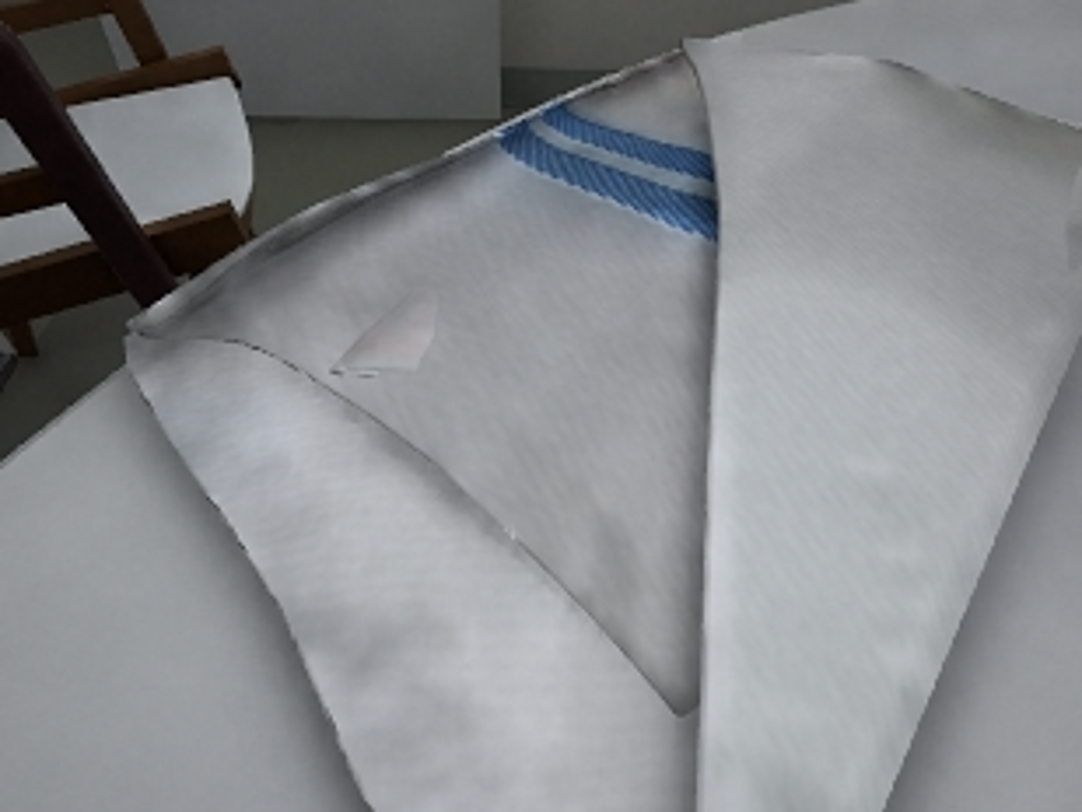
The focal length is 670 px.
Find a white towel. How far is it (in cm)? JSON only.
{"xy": [537, 421], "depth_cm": 8.4}
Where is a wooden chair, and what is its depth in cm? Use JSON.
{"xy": [162, 162], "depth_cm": 83.3}
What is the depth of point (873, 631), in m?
0.068
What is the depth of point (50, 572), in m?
0.077
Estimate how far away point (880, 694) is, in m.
0.064
